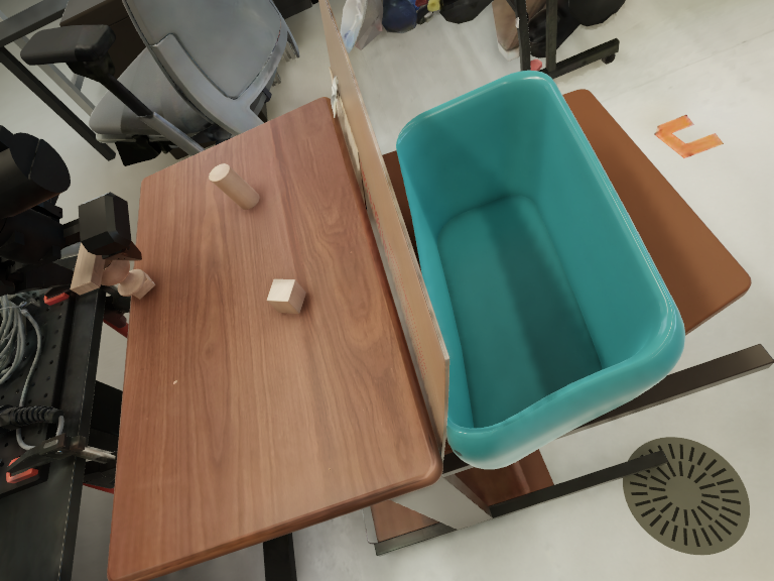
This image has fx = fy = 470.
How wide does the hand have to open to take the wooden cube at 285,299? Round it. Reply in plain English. Somewhere near 0.04 m.
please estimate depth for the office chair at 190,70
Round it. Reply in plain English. Roughly 1.09 m.
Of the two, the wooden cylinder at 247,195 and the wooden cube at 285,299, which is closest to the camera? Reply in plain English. Pretty sure it's the wooden cube.
